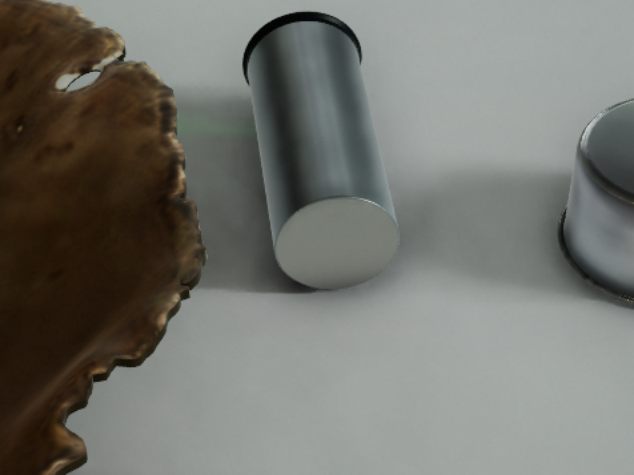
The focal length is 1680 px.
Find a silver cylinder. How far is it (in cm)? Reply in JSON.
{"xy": [316, 128], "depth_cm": 44.7}
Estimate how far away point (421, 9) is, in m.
0.54
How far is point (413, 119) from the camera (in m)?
0.50
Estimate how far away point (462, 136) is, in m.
0.49
